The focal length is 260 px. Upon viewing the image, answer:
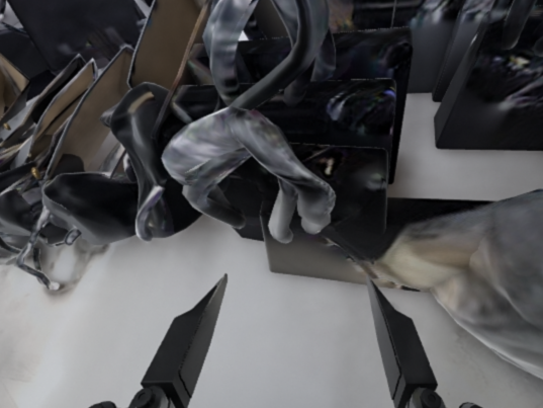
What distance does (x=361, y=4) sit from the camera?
381 millimetres

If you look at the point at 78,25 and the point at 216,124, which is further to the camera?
the point at 78,25

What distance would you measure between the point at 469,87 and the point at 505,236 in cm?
20.1

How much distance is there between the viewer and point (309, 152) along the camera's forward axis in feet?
0.650

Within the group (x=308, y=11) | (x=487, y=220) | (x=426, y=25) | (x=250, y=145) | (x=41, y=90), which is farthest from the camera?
(x=41, y=90)

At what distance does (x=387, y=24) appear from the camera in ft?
1.282

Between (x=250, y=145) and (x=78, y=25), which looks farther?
(x=78, y=25)

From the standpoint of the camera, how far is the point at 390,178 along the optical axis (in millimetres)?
361

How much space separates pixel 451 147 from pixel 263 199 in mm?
310

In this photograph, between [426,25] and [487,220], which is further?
[426,25]

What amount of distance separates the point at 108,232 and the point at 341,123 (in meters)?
0.333

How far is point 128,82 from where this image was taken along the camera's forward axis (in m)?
0.304

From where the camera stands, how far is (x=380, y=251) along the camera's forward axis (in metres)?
0.261

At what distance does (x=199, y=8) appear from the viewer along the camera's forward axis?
39.2 centimetres

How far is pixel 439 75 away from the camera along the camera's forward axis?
38.8cm

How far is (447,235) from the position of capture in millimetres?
220

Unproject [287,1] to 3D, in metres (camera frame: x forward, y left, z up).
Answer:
(0.156, -0.012, 0.117)

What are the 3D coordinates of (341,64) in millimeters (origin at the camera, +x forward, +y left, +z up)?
(243, -69, 131)

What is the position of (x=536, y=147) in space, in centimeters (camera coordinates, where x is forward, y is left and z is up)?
(32.2, -38.3, 8.1)

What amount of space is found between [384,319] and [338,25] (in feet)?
1.511

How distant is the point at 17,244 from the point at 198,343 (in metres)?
0.550

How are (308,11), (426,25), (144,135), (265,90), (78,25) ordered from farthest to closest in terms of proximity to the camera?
(78,25) > (426,25) > (144,135) > (265,90) > (308,11)

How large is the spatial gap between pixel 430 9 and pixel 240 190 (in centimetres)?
35.7
